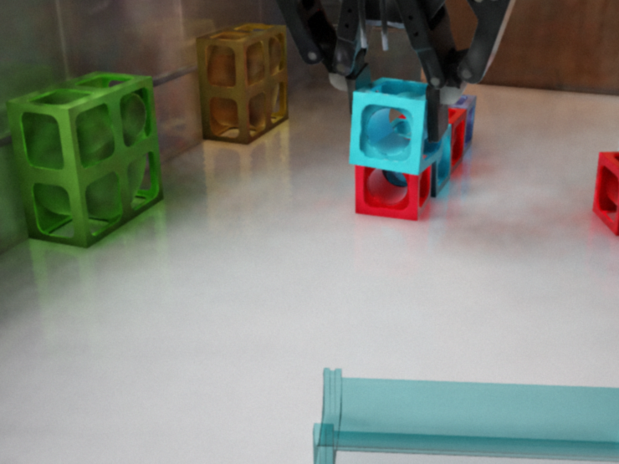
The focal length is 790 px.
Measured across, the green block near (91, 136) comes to ninety-seven millimetres.
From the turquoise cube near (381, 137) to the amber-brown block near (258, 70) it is two hundred fifty millimetres.
